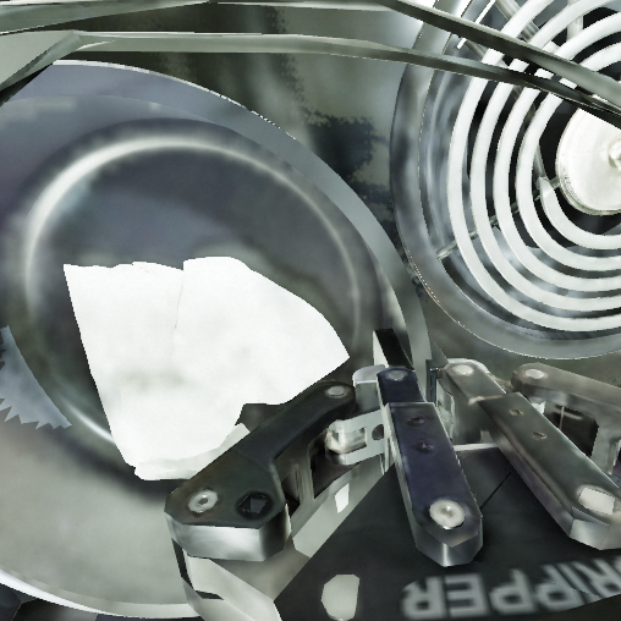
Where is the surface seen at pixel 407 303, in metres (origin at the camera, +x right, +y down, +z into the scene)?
(0.030, -0.002, 0.132)

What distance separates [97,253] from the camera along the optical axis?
0.675ft

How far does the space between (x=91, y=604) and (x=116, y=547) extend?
24 mm

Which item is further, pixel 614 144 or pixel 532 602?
pixel 614 144

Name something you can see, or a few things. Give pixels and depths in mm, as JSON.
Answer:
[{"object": "white cloth", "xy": [234, 356], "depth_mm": 210}]

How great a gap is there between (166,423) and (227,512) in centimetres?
12.5

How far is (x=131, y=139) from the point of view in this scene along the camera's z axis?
7.39 inches

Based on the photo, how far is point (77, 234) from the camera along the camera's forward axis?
0.203 meters

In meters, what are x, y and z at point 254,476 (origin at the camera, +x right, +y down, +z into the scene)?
(-0.011, 0.034, 0.089)

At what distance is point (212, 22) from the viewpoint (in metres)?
0.197

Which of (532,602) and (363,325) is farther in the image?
(363,325)

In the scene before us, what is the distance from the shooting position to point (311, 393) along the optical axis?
4.72 inches

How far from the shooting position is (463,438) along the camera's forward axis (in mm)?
112

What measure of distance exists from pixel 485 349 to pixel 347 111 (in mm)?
154

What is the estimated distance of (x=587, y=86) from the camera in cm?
9.1

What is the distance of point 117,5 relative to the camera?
0.081m

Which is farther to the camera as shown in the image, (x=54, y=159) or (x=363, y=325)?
(x=363, y=325)

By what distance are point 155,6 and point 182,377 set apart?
0.519 feet
